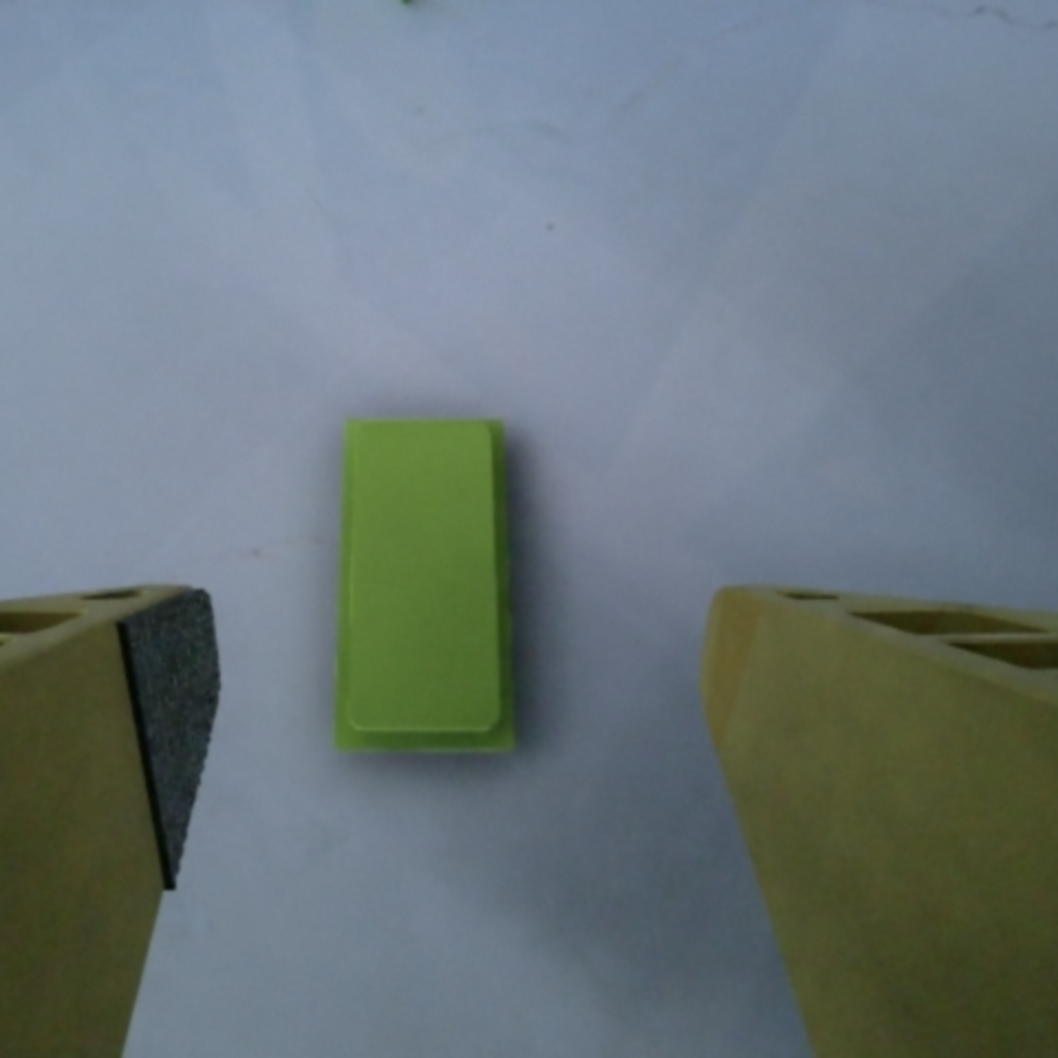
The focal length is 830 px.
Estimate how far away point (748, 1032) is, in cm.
13.9
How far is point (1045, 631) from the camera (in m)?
0.064
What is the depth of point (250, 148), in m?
0.200
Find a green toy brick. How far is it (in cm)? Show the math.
Position in the image: (408, 686)
Edges: (424, 418), (424, 751)
Span in the image = 751 - 418 = 333 px
True span ≈ 6.2 cm
Distance = focal length × true span / span in the image = 830 × 6.2 / 333 = 15.5 cm
